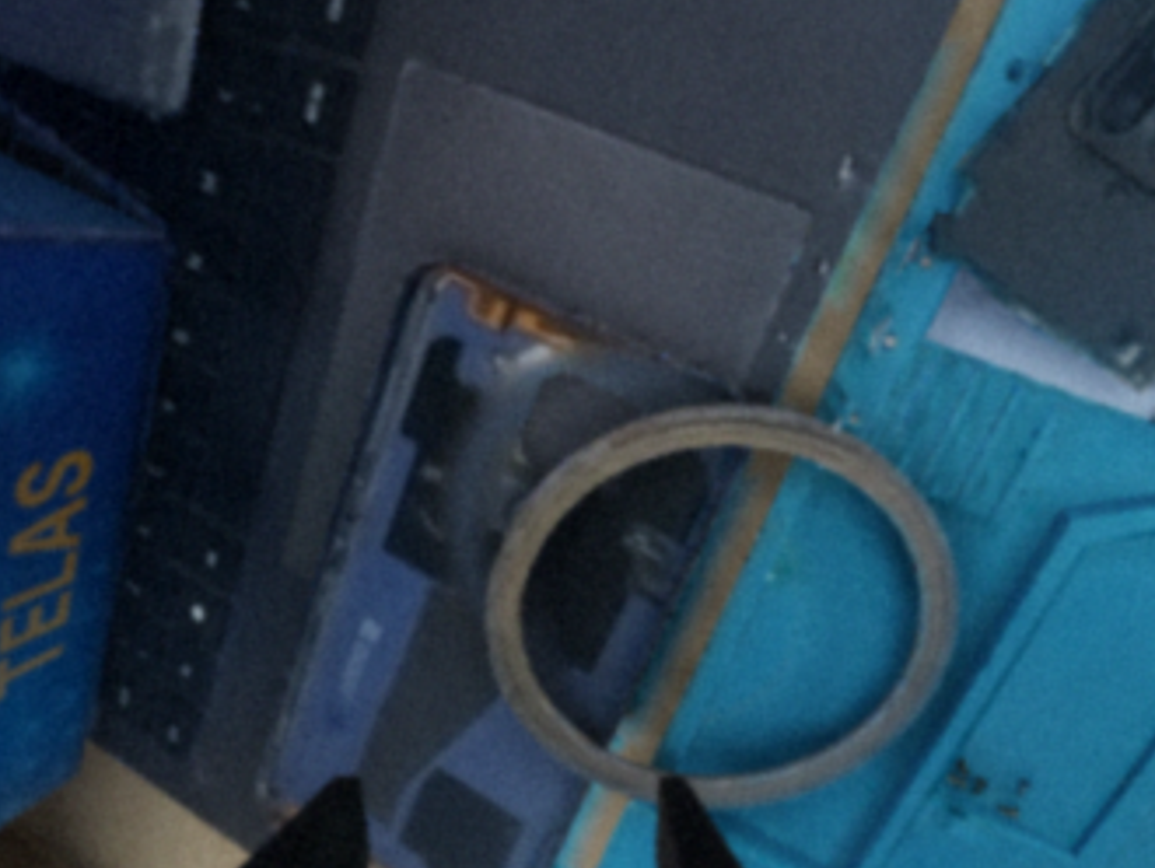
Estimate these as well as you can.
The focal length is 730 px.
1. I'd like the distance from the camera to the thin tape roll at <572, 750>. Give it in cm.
15.1 cm
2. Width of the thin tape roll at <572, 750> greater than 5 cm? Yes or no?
Yes
